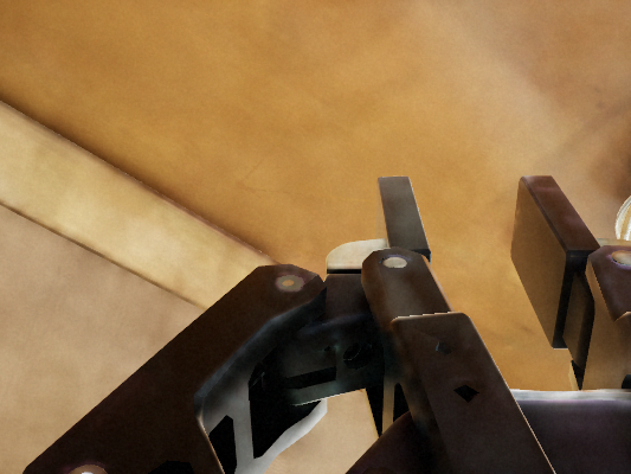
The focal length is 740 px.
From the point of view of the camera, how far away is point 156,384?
98 mm

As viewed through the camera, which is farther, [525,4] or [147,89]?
[147,89]

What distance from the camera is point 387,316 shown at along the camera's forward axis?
0.111 meters

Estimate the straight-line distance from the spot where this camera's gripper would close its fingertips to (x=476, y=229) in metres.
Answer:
0.166

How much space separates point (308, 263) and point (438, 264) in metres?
0.061

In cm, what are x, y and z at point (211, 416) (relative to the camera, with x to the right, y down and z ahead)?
(-1.4, 2.4, 10.0)

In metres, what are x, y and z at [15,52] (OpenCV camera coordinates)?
(-0.111, -0.068, 0.274)

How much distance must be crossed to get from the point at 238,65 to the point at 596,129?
0.470 ft

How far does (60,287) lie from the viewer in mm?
263

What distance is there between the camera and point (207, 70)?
0.916 ft

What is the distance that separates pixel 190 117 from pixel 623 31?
0.164 meters

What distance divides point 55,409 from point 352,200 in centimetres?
14.8

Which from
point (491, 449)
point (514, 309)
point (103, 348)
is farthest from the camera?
point (514, 309)

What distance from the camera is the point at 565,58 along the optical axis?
276 millimetres

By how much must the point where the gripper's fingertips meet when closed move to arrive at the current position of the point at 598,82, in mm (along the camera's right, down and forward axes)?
(74, -54, 112)

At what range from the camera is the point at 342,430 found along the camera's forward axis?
31.8cm

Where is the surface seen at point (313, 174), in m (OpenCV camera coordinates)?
(-0.001, -0.026, 0.312)

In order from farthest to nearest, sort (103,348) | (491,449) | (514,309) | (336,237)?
(514,309) > (336,237) > (103,348) > (491,449)

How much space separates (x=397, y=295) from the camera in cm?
11.6

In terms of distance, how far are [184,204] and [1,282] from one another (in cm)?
9.3

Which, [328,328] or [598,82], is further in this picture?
[598,82]

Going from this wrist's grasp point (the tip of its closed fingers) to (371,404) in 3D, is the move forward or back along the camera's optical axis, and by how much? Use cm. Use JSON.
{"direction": "back", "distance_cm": 4.3}

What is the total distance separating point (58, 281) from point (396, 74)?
0.145 meters

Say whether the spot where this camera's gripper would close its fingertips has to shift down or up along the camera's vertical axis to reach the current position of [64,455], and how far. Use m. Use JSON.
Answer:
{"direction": "down", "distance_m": 0.030}

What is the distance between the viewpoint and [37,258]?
10.33 inches

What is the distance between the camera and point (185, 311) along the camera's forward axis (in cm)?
29.4

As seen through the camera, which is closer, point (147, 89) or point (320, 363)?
point (320, 363)
